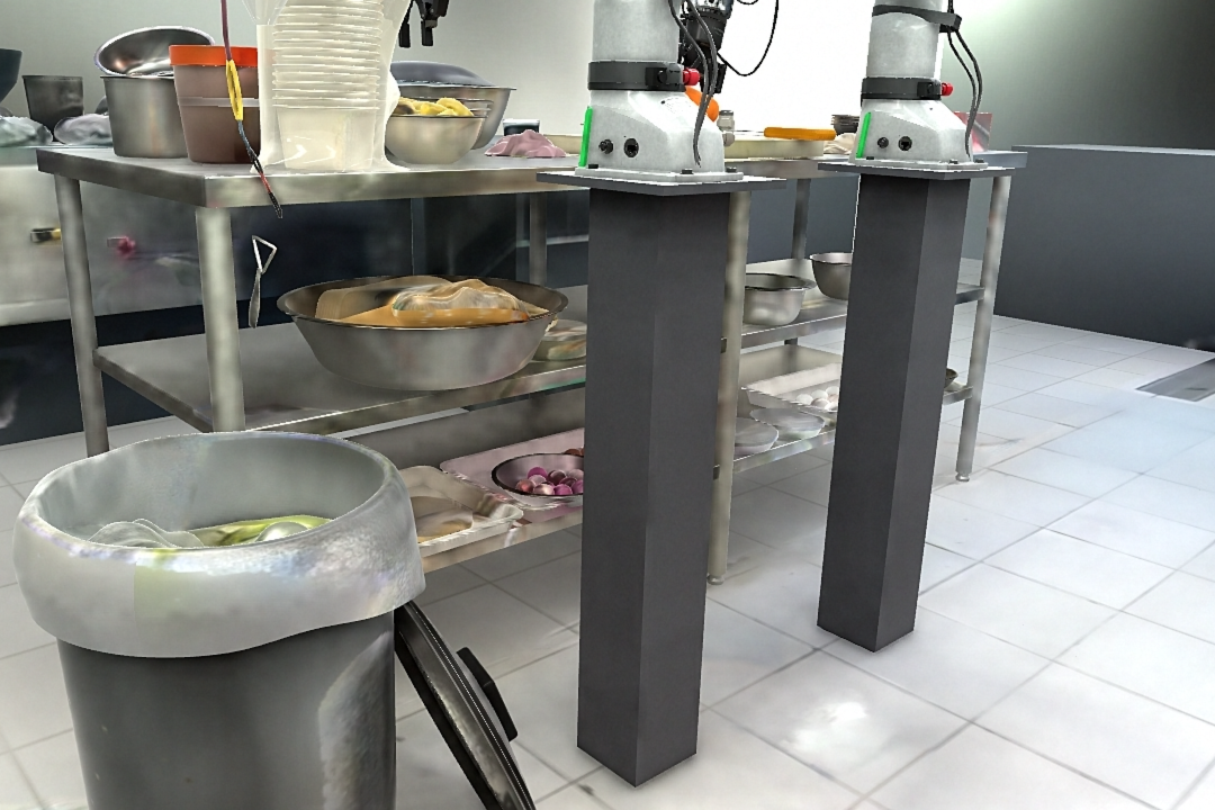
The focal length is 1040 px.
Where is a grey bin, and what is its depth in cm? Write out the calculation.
Location: (216, 617)
Edges: (33, 620), (393, 620)
Apparent size = 393 - 33 = 360 px
True size ≈ 34.4 cm
Depth = focal length · true size / apparent size = 1040 · 34.4 / 360 = 99.4 cm
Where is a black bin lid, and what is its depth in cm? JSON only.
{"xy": [451, 705], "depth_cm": 115.4}
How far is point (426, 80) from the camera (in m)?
1.88
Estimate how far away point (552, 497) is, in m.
1.76
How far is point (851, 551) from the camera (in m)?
1.90
